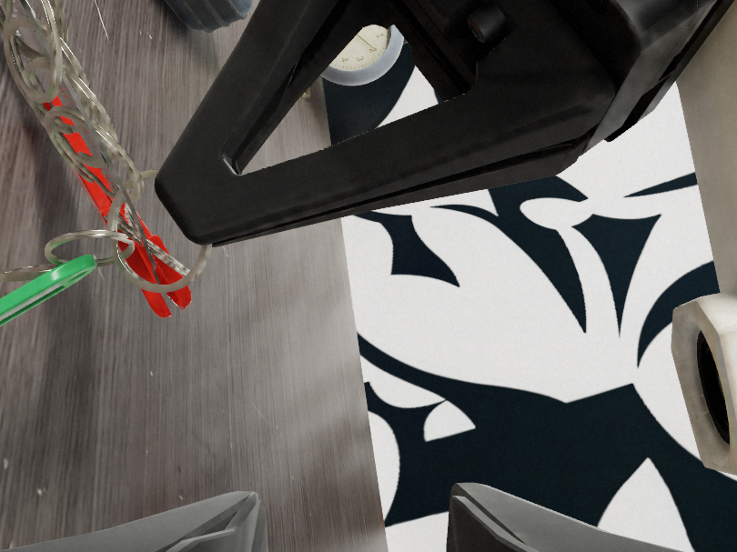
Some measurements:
sensor-to-spot at (114,27) distance (inches): 17
the green key tag at (20,299) z distance from camera (inches): 7
the spot at (323,400) distance to camera (inches): 21
the spot at (369,472) depth (from camera) (inches): 23
camera range to the spot at (216,484) (inches): 14
the spot at (160,232) depth (inches): 16
